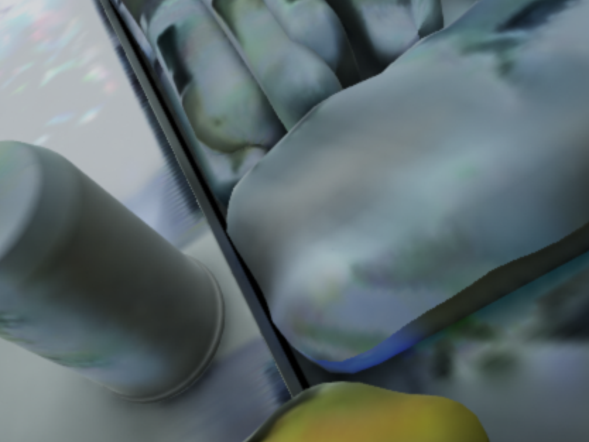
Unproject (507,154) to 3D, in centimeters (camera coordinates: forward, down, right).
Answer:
(31.6, -3.5, 11.3)

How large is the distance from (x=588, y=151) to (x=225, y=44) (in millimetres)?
274

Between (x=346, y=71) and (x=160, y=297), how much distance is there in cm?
22.2

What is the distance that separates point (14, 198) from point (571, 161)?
0.890 ft

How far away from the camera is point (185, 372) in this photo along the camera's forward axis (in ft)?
1.128

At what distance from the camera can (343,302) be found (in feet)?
1.066

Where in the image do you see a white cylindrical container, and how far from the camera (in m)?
[106,271], 0.274 m

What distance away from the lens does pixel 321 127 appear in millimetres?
379

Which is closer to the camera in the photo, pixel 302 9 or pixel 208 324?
pixel 208 324

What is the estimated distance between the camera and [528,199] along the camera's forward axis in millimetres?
318

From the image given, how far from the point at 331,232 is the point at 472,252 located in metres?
0.078

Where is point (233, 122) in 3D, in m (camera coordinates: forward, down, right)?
(0.424, -0.070, -0.043)

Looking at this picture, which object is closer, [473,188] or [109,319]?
[109,319]

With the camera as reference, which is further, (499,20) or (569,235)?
(499,20)

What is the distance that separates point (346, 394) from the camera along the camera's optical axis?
27.6 cm

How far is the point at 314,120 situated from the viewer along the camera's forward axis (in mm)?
385

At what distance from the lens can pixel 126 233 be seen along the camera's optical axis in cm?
29.1

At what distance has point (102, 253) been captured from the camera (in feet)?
0.889
